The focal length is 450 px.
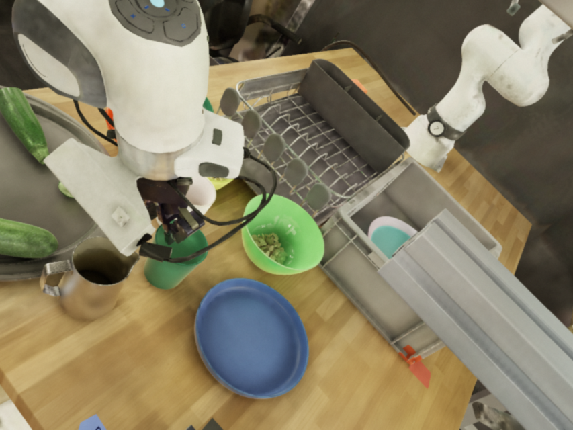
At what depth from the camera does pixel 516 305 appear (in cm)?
23.0

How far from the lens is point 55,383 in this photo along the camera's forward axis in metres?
0.502

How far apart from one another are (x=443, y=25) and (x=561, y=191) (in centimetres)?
69.3

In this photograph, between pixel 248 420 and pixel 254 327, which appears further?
pixel 254 327

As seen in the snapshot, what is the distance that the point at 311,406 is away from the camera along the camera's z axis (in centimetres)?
65.8

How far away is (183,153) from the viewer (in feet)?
1.435

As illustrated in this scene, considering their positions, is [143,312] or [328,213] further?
[328,213]

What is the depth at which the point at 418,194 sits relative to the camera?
1.094 metres

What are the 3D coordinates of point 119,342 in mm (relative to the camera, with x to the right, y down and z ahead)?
(-213, 162, 568)

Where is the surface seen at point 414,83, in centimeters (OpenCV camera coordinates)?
(47.3, -48.4, 167.1)

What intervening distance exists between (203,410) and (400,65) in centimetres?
146.6

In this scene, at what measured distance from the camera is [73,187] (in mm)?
441

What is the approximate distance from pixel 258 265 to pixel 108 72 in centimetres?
43.9

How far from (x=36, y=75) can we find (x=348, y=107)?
29.73 inches

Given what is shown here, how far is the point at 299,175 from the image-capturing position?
806 millimetres

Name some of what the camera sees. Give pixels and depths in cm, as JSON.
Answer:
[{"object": "silver metal pitcher", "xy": [91, 259], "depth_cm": 58.1}, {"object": "dish rack cutlery box", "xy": [359, 111], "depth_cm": 103.4}, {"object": "bright green bowl", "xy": [283, 215], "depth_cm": 83.1}, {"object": "grey dish rack", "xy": [299, 168], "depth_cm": 79.9}, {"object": "blue dish", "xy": [265, 328], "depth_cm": 69.6}]

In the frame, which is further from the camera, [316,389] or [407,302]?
[316,389]

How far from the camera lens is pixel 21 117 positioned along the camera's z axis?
2.145 feet
